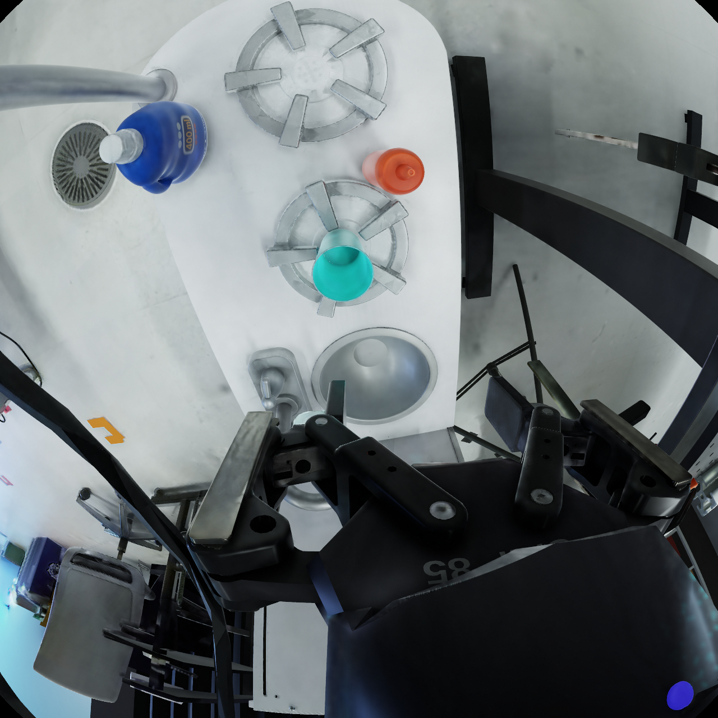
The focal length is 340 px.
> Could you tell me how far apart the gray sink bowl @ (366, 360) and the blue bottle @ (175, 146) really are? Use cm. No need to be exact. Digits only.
37
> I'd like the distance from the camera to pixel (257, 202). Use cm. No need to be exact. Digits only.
29
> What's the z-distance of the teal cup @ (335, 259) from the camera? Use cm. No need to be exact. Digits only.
32
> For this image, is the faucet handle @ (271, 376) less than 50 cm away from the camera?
Yep
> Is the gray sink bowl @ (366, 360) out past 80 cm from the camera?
Nope
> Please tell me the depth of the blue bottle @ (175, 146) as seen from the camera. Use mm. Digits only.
189
